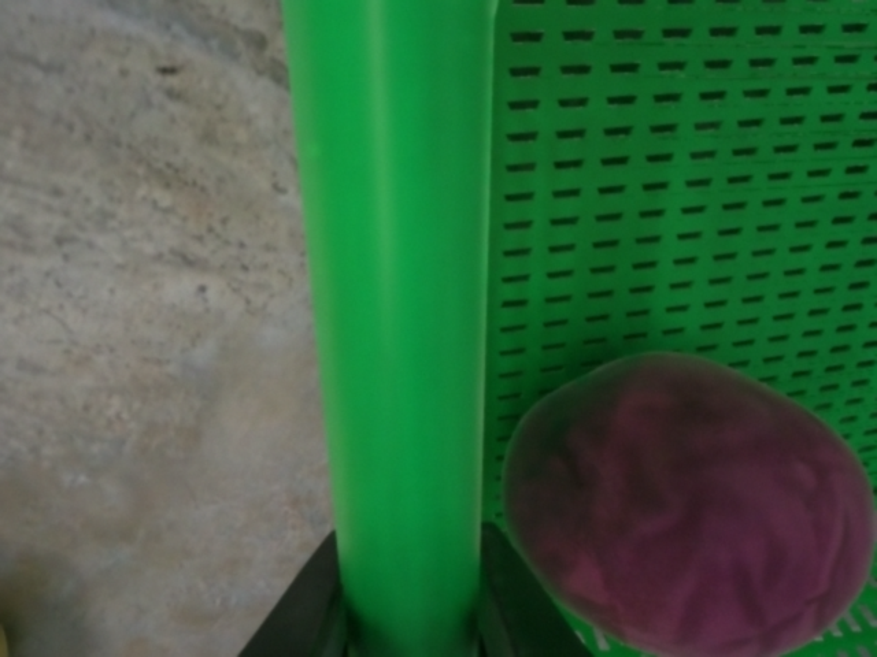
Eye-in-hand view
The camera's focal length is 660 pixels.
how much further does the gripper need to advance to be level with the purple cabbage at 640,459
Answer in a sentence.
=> Depth-wise, along the approach, the purple cabbage at 640,459 lies in front of the fingers by 3.0 centimeters.
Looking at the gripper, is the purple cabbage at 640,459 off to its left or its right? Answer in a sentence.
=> In this image, the purple cabbage at 640,459 sits on the gripper's right.
